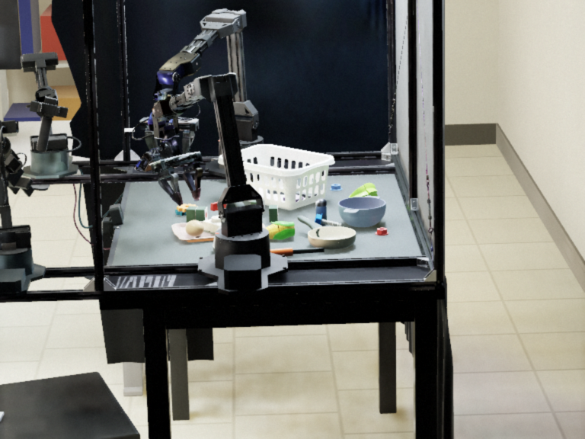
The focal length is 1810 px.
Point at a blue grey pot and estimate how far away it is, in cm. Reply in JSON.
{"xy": [369, 208], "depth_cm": 456.7}
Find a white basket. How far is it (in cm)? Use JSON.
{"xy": [284, 186], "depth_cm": 463.0}
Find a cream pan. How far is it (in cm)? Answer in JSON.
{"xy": [330, 238], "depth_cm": 439.9}
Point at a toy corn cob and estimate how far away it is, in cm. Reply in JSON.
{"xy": [289, 230], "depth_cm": 439.6}
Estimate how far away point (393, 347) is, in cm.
526.8
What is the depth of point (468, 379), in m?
5.583
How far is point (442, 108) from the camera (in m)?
3.923
